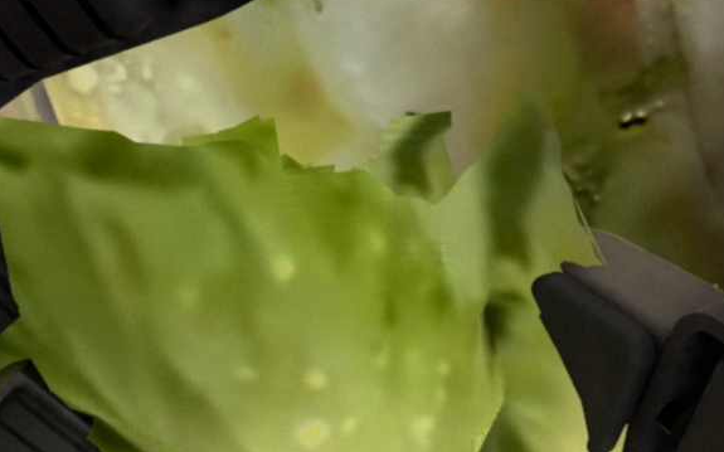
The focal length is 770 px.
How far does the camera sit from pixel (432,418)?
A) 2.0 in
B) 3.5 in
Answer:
B)
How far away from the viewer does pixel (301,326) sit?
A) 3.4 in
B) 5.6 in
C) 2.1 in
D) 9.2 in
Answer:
A)
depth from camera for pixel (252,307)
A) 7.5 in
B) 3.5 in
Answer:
B)
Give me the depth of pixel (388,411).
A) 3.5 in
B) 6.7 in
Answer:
A)
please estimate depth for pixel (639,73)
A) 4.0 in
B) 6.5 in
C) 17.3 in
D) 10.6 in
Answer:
D)
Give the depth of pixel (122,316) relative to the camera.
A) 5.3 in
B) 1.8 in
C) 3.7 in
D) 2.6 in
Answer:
C)
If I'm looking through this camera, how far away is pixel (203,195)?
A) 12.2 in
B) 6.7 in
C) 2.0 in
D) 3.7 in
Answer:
D)
